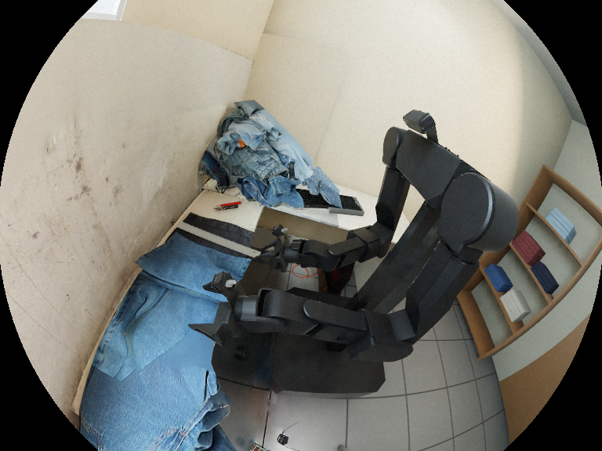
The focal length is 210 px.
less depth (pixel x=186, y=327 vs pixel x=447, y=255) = pixel x=447, y=255
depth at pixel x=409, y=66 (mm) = 846
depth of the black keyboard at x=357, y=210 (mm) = 1078
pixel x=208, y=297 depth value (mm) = 491
